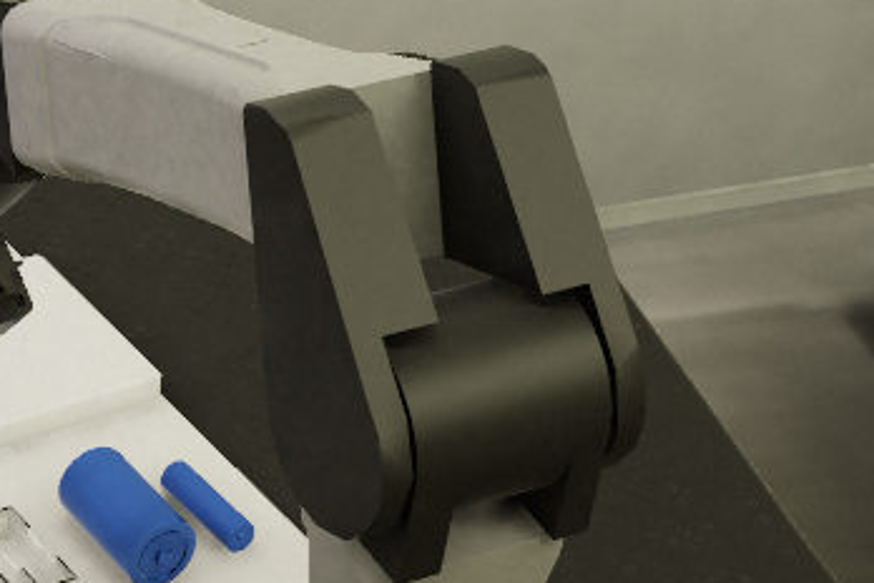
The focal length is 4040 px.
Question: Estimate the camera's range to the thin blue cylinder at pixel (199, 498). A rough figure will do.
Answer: 1.7 m

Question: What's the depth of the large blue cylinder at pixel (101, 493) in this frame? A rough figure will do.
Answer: 1.7 m

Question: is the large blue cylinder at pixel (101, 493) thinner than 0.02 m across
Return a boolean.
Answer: False

